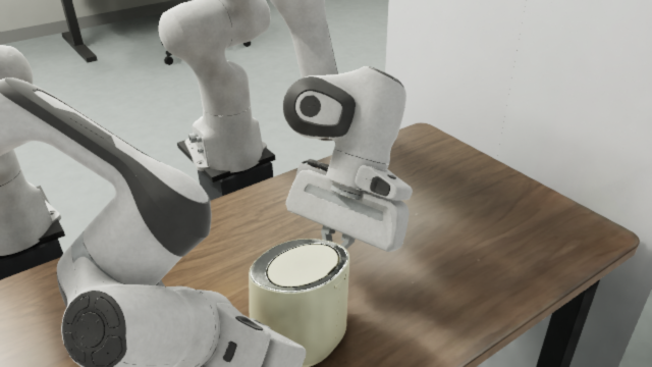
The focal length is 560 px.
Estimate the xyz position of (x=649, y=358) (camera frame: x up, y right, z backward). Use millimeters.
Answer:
(-538, 996, -1727)

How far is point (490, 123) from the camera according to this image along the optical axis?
4.167 ft

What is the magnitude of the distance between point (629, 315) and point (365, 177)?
694 mm

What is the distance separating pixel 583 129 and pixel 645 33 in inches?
8.43

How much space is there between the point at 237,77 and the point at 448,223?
0.546 meters

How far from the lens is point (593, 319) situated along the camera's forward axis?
3.977ft

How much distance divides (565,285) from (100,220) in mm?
742

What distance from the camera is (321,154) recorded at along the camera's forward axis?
109.09 inches

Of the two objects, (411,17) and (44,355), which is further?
(411,17)

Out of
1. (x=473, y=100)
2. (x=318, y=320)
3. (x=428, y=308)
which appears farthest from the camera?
(x=473, y=100)

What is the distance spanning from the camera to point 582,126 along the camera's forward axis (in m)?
1.081

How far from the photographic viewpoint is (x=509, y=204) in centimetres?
113.2

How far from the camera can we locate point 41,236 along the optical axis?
44.14 inches

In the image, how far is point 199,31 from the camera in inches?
43.85

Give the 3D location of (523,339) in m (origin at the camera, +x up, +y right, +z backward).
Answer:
(-0.395, 0.498, -1.418)

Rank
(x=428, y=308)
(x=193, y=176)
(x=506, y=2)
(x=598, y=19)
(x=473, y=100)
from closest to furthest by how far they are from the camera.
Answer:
1. (x=428, y=308)
2. (x=598, y=19)
3. (x=506, y=2)
4. (x=473, y=100)
5. (x=193, y=176)

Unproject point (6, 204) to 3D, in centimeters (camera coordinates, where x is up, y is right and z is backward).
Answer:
(-3.9, -59.8, -105.1)

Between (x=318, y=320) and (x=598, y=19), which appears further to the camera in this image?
(x=598, y=19)

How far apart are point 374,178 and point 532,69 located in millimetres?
518

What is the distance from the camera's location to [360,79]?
32.41 inches

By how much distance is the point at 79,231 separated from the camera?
2281 mm

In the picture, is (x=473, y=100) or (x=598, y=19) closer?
(x=598, y=19)

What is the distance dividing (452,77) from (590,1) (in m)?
0.378
